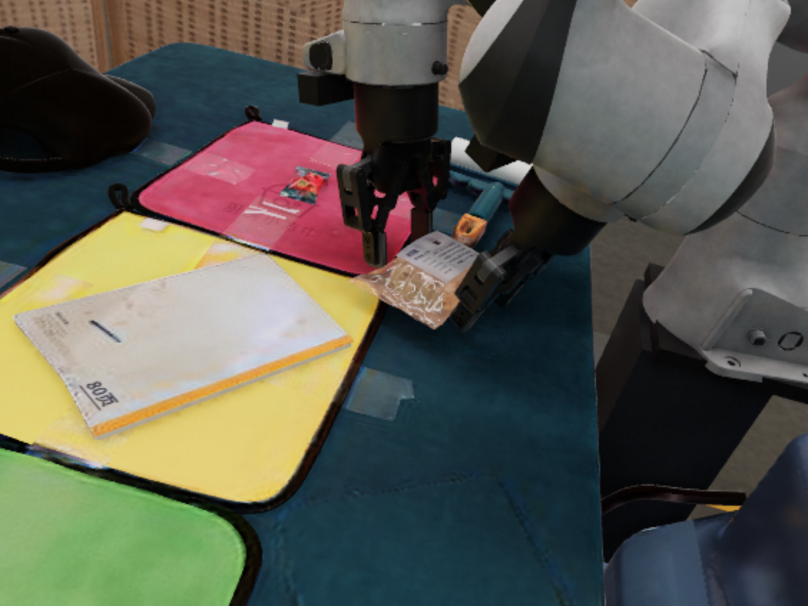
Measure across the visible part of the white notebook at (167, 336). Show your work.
Physical size ≈ 20.9 cm
Opposite edges: (60, 376), (300, 287)
Apparent size = sqrt((300 - 60)^2 + (376 - 287)^2) = 256 px
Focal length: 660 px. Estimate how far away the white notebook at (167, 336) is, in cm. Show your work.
Depth = focal length * physical size / apparent size = 660 * 20.9 / 256 = 53.9 cm
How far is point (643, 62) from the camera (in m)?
0.33
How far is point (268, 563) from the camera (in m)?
0.41
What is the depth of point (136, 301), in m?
0.56
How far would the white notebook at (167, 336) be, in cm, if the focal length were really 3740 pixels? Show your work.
Depth = focal length * physical size / apparent size = 3740 * 20.9 / 256 = 305.3 cm
